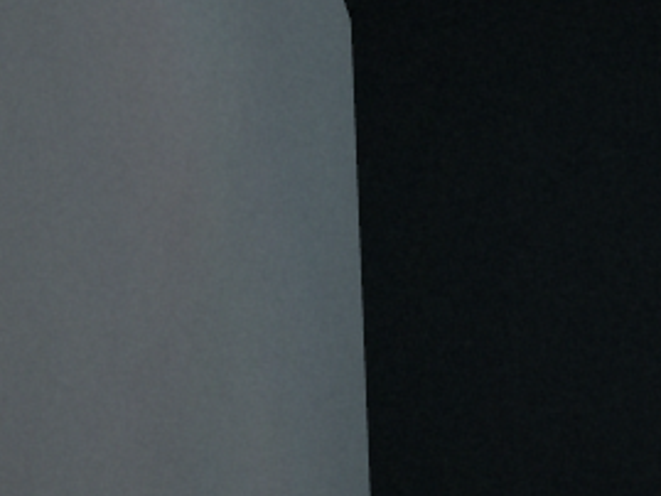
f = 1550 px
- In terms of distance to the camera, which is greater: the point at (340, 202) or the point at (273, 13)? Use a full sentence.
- Depth comparison of the point at (340, 202) and the point at (273, 13): the farther is the point at (340, 202).
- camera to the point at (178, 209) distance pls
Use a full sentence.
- The estimated depth of the point at (178, 209) from the camera is 598mm.
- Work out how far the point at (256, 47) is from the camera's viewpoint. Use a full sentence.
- The distance from the camera to the point at (256, 47) is 779mm.
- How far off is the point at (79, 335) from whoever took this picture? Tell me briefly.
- The camera is separated from the point at (79, 335) by 471mm.
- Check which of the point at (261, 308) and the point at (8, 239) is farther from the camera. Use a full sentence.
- Ranking the point at (261, 308) and the point at (8, 239) by depth, the farther comes out as the point at (261, 308).
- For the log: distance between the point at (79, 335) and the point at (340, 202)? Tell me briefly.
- Straight-line distance, the point at (79, 335) to the point at (340, 202): 520mm.
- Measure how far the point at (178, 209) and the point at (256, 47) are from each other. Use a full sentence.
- The straight-line distance between the point at (178, 209) and the point at (256, 47) is 201mm.
